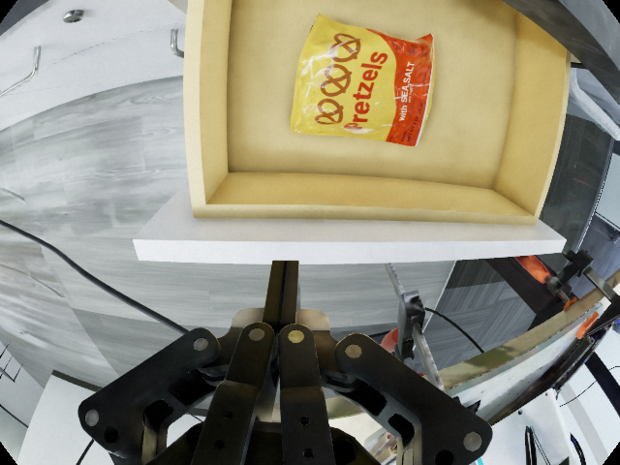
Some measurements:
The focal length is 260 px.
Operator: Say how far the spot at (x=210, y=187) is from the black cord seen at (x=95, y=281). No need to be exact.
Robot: Approximately 16 cm.
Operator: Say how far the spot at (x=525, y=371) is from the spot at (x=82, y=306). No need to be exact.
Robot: Approximately 209 cm.
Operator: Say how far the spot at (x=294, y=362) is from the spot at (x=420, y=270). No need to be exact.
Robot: Approximately 135 cm.
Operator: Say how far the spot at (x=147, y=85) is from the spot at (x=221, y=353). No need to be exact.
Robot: Approximately 105 cm.
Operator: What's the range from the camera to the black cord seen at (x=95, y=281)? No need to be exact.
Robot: It's about 19 cm away.
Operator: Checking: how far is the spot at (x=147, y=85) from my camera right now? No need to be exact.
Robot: Estimated at 72 cm.
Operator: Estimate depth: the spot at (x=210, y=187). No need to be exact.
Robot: Close to 19 cm.
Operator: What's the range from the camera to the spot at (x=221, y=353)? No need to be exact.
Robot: The spot at (x=221, y=353) sits about 8 cm away.
